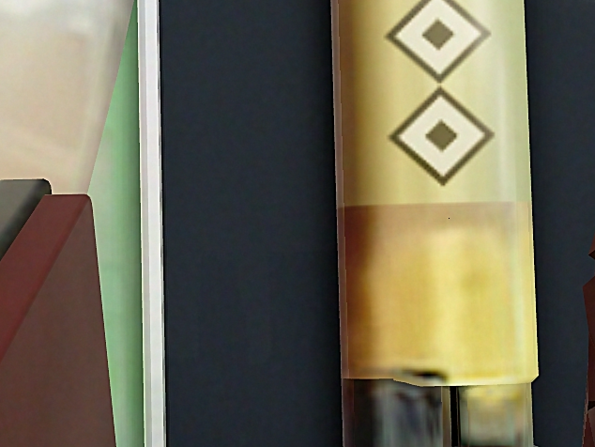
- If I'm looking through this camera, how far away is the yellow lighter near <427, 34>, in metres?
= 0.134
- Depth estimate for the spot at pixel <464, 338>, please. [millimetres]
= 131
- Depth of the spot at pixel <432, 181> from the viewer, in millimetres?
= 132
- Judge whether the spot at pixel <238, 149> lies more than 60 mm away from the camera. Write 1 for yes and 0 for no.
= 1
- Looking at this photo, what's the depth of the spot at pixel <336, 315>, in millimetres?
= 141
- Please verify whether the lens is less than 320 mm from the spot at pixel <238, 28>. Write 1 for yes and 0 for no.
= 1
